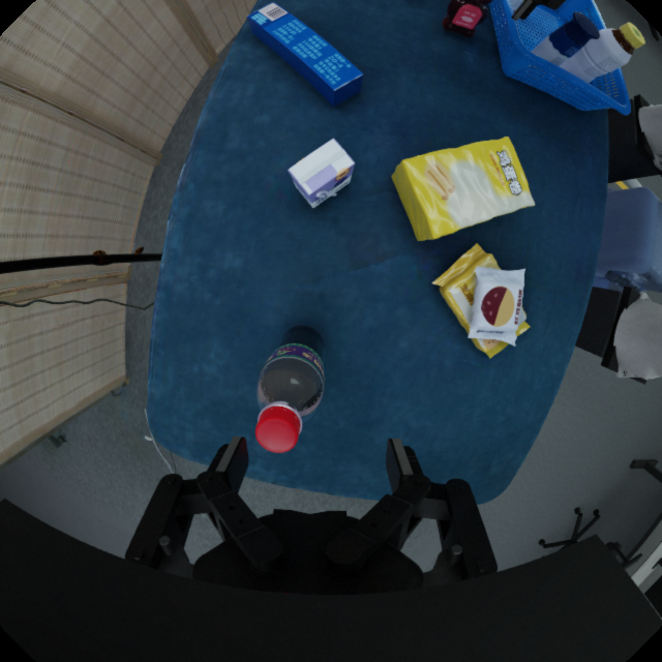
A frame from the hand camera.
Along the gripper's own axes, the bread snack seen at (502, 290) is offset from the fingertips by 0.230 m right, 0.083 m up and 0.194 m forward.
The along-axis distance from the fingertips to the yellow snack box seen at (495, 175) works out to 0.181 m.
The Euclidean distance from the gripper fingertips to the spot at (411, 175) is 0.294 m.
